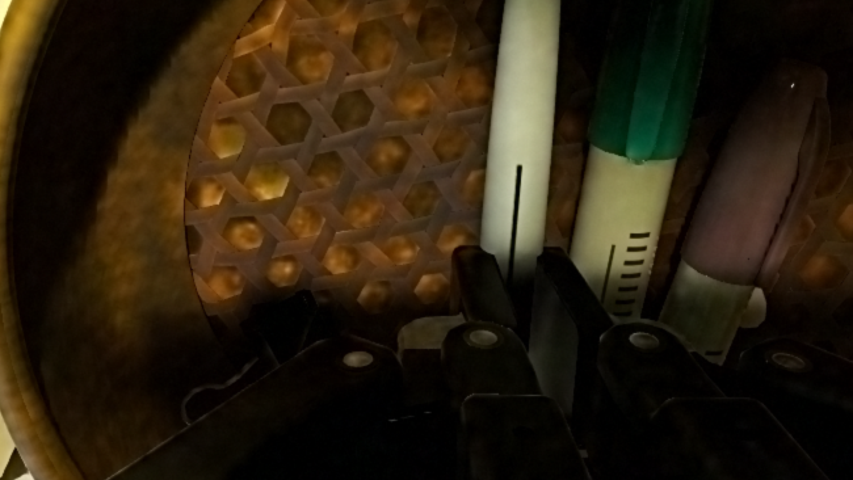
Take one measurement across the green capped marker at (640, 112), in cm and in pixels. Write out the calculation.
Real span ≈ 2.1 cm
Opposite edges: (593, 102), (690, 123)
Span in the image = √((690 − 593)² + (123 − 102)²) = 99 px
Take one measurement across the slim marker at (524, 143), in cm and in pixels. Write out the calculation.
Real span ≈ 1.1 cm
Opposite edges: (488, 141), (552, 146)
Span in the image = √((552 − 488)² + (146 − 141)²) = 64 px
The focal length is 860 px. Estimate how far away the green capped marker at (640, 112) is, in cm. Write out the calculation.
Depth = focal length × real span ÷ span in the image = 860 × 2.1 ÷ 99 = 18.2 cm
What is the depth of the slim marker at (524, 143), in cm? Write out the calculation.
Depth = focal length × real span ÷ span in the image = 860 × 1.1 ÷ 64 = 14.8 cm
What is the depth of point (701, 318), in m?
0.203
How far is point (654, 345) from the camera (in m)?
0.122
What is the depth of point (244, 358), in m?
0.228
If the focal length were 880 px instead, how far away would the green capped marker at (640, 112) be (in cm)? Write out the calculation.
Depth = focal length × real span ÷ span in the image = 880 × 2.1 ÷ 99 = 18.7 cm
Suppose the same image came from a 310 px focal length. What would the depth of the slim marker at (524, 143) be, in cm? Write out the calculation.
Depth = focal length × real span ÷ span in the image = 310 × 1.1 ÷ 64 = 5.3 cm
